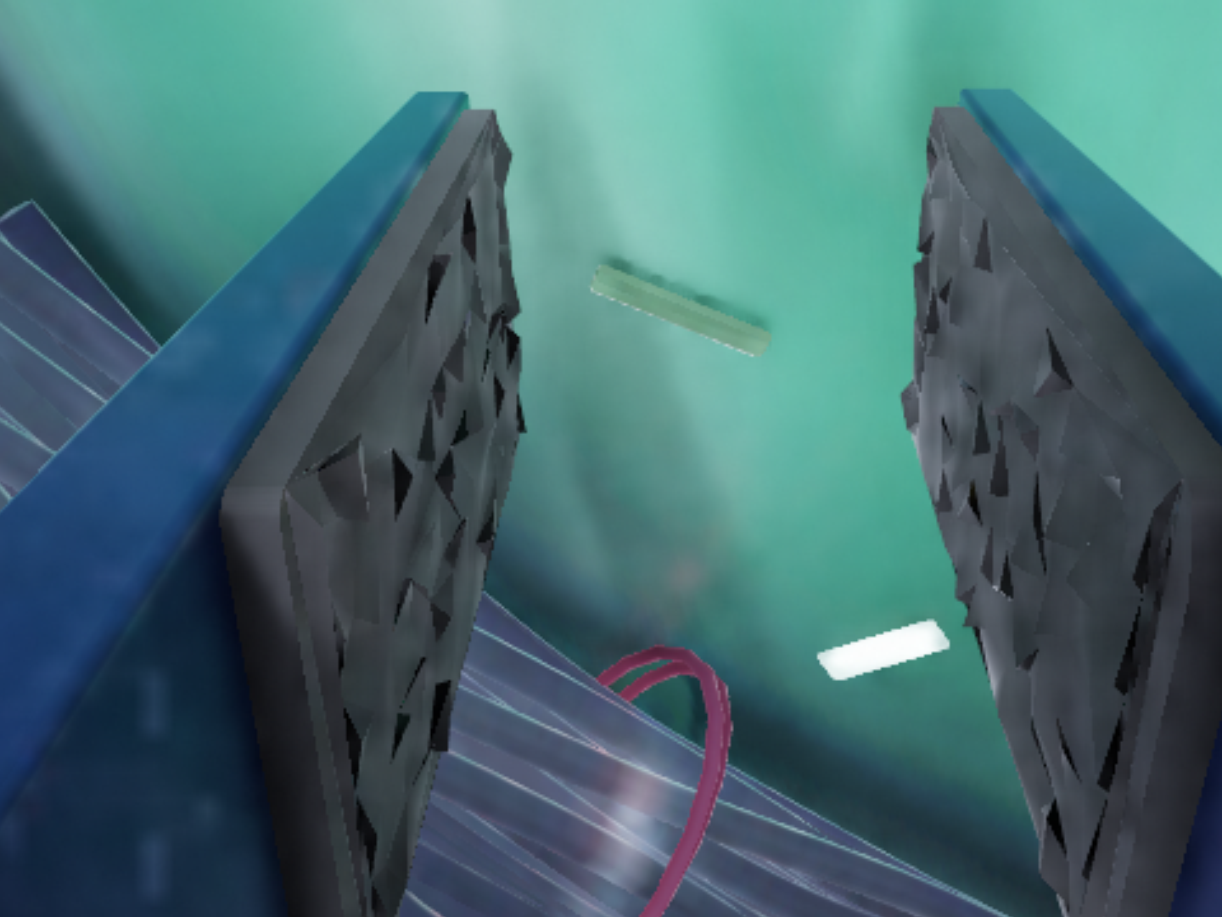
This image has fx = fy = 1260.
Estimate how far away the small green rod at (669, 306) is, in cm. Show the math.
Physical span ≈ 1.8 cm
Opposite edges: (593, 276), (766, 346)
Apparent span = √((766 - 593)² + (346 - 276)²) = 187 px
Depth = focal length × physical span / apparent span = 1260 × 1.8 / 187 = 12.1 cm
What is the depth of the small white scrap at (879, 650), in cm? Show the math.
Physical span ≈ 1.3 cm
Opposite edges: (825, 667), (941, 633)
Apparent span = √((941 - 825)² + (667 - 633)²) = 121 px
Depth = focal length × physical span / apparent span = 1260 × 1.3 / 121 = 13.5 cm
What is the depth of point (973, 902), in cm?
14.1
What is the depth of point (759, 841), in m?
0.13
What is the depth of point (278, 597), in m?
0.04
